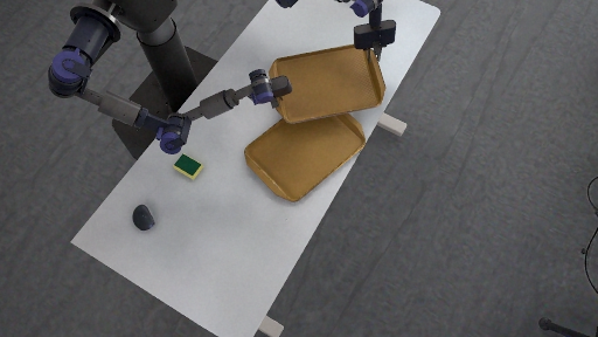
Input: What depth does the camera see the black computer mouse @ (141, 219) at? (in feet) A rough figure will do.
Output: 7
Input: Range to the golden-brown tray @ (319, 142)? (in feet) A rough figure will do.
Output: 8
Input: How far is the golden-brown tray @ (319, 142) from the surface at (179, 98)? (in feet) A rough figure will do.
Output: 2
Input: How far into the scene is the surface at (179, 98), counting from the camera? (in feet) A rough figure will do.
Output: 9
